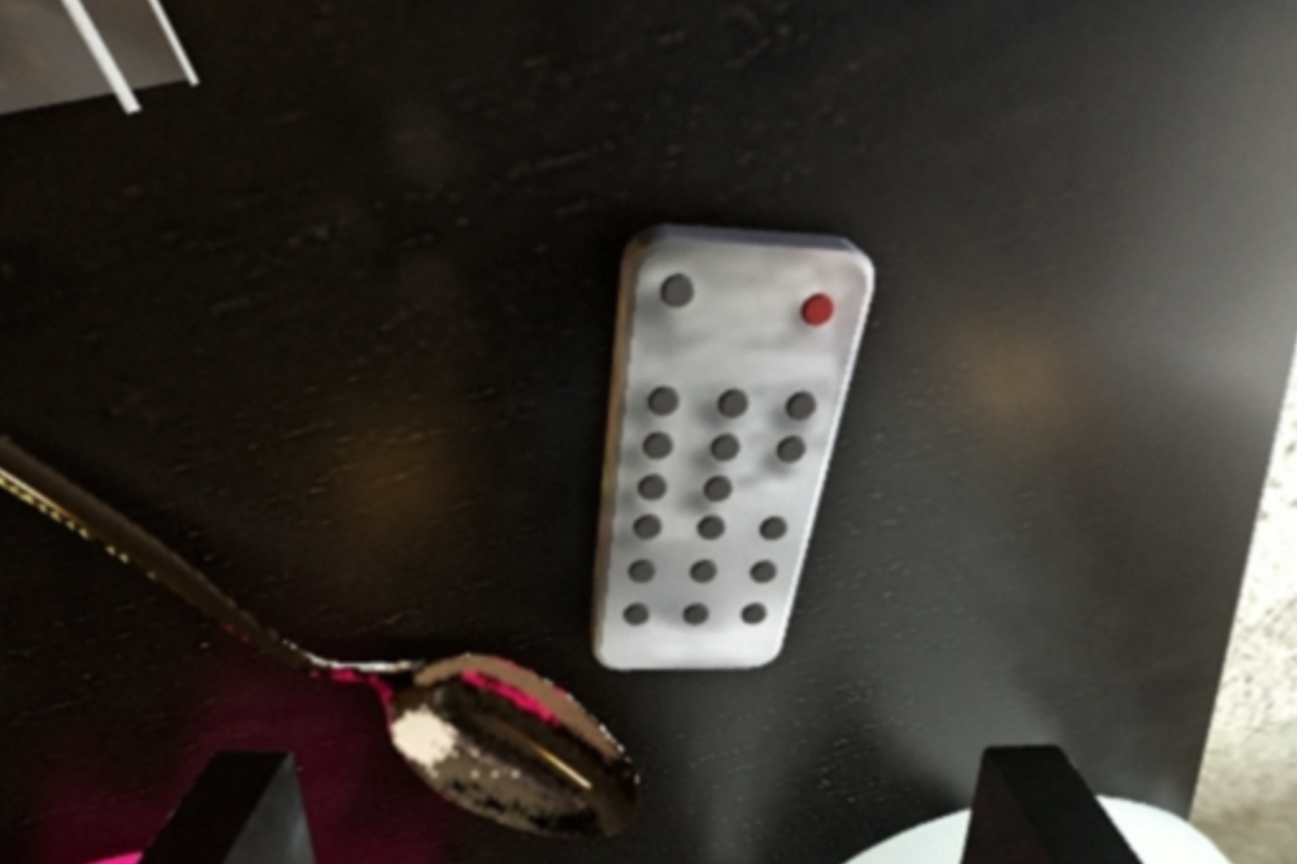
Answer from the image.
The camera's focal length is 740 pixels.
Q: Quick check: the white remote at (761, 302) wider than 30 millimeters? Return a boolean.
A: true
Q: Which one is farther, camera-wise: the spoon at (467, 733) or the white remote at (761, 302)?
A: That's the spoon.
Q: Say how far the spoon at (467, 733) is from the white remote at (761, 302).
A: My estimate is 12.8 centimeters.
